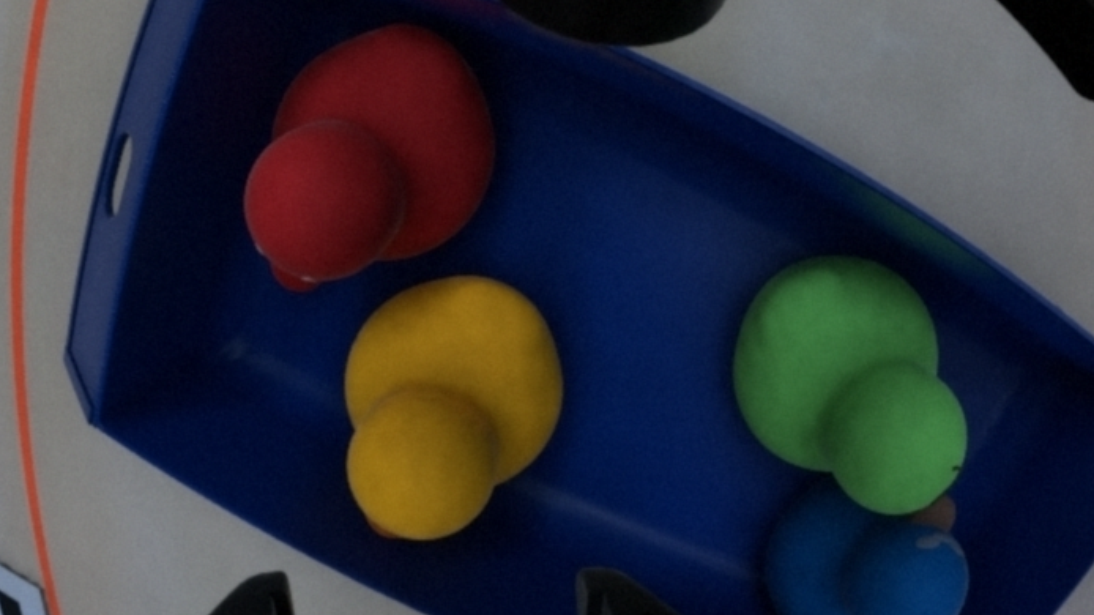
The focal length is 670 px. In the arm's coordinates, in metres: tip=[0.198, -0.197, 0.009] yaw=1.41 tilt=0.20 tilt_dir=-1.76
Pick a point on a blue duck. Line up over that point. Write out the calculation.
Blue duck: at (886, 585)
Going straight down, the gripper lands at: (520, 446)
Offset right in the image ≈ 0.074 m
Offset up in the image ≈ -0.016 m
Image right, in the arm's axes = (cos(yaw), sin(yaw)) = (cos(1.41), sin(1.41)) = (0.160, 0.987)
Image up, in the arm's axes = (-sin(yaw), cos(yaw)) = (-0.987, 0.160)
Move = offset right * image right + offset up * image up = 0.074 * (0.160, 0.987) + (-0.016) * (-0.987, 0.160) = (0.028, 0.070) m
Goal = tip + move = (0.198, -0.197) + (0.028, 0.070) = (0.226, -0.127) m
Distance to move = sqrt(0.028^2 + 0.070^2) = 0.075 m
Lined up already (within 0.02 m)? 0.075 >= 0.02, so no
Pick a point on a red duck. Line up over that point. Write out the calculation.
Red duck: at (380, 167)
Going straight down, the gripper lands at: (520, 446)
Offset right in the image ≈ -0.022 m
Offset up in the image ≈ 0.054 m
Image right, in the arm's axes = (cos(yaw), sin(yaw)) = (cos(1.41), sin(1.41)) = (0.160, 0.987)
Image up, in the arm's axes = (-sin(yaw), cos(yaw)) = (-0.987, 0.160)
Move = offset right * image right + offset up * image up = -0.022 * (0.160, 0.987) + 0.054 * (-0.987, 0.160) = (-0.057, -0.013) m
Goal = tip + move = (0.198, -0.197) + (-0.057, -0.013) = (0.141, -0.210) m
Distance to move = sqrt((-0.057)^2 + (-0.013)^2) = 0.058 m
Lined up already (within 0.02 m)? 0.058 >= 0.02, so no
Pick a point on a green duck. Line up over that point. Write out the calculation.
Green duck: at (869, 382)
Going straight down, the gripper lands at: (520, 446)
Offset right in the image ≈ 0.062 m
Offset up in the image ≈ 0.021 m
Image right, in the arm's axes = (cos(yaw), sin(yaw)) = (cos(1.41), sin(1.41)) = (0.160, 0.987)
Image up, in the arm's axes = (-sin(yaw), cos(yaw)) = (-0.987, 0.160)
Move = offset right * image right + offset up * image up = 0.062 * (0.160, 0.987) + 0.021 * (-0.987, 0.160) = (-0.011, 0.065) m
Goal = tip + move = (0.198, -0.197) + (-0.011, 0.065) = (0.187, -0.132) m
Distance to move = sqrt((-0.011)^2 + 0.065^2) = 0.066 m
Lined up already (within 0.02 m)? 0.066 >= 0.02, so no
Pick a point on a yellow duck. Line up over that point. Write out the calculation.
Yellow duck: at (478, 398)
Going straight down, the gripper lands at: (520, 446)
Offset right in the image ≈ -0.008 m
Offset up in the image ≈ 0.012 m
Image right, in the arm's axes = (cos(yaw), sin(yaw)) = (cos(1.41), sin(1.41)) = (0.160, 0.987)
Image up, in the arm's axes = (-sin(yaw), cos(yaw)) = (-0.987, 0.160)
Move = offset right * image right + offset up * image up = -0.008 * (0.160, 0.987) + 0.012 * (-0.987, 0.160) = (-0.013, -0.006) m
Goal = tip + move = (0.198, -0.197) + (-0.013, -0.006) = (0.185, -0.203) m
Distance to move = sqrt((-0.013)^2 + (-0.006)^2) = 0.014 m
Lined up already (within 0.02 m)? 0.014 < 0.02, so yes
